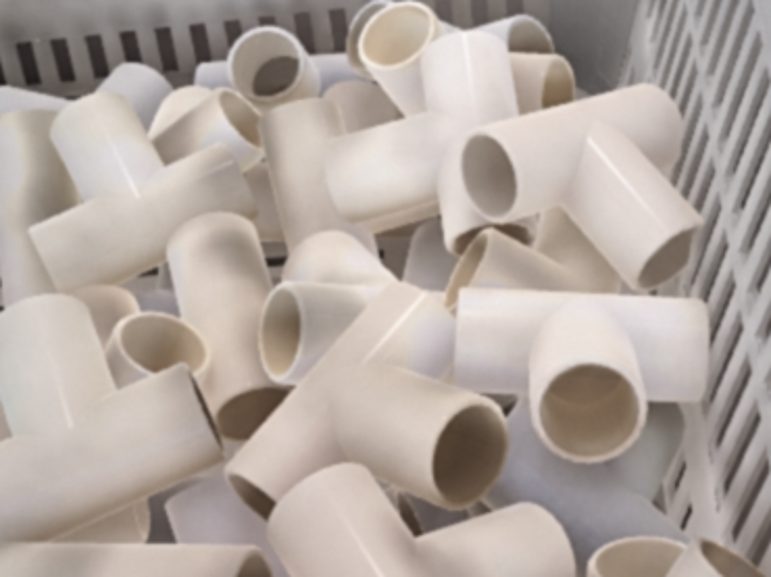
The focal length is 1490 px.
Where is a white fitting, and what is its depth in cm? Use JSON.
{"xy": [17, 490], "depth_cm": 23.5}
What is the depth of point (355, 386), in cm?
24.0
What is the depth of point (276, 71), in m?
0.359
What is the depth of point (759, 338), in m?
0.234
